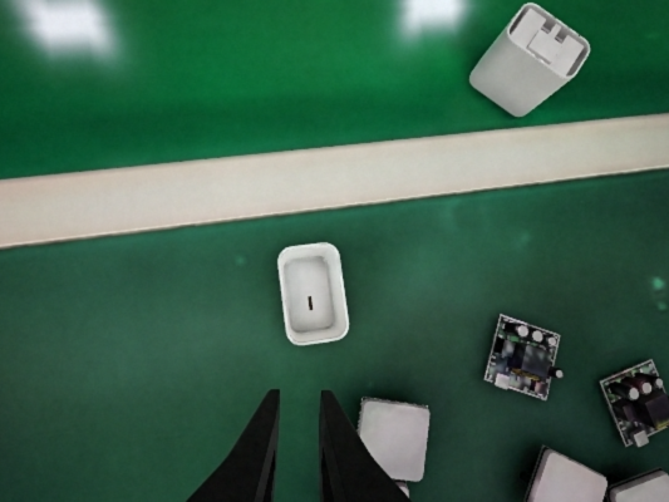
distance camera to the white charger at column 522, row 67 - 19.6 centimeters.
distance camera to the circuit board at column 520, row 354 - 19.4 centimeters.
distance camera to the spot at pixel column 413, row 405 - 17.9 centimeters.
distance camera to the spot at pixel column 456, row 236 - 21.4 centimeters.
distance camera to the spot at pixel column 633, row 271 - 22.6 centimeters.
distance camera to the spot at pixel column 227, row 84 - 21.0 centimeters.
